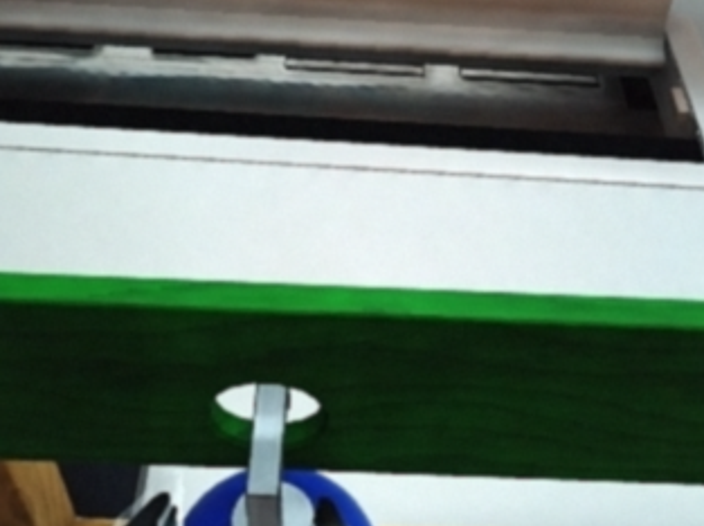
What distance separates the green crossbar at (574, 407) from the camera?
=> 0.103 m.
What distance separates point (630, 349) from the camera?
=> 0.095 m.
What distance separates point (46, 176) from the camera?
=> 0.328 m.
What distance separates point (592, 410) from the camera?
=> 0.103 m.
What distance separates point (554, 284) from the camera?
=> 0.304 m.
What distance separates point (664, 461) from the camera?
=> 0.111 m.
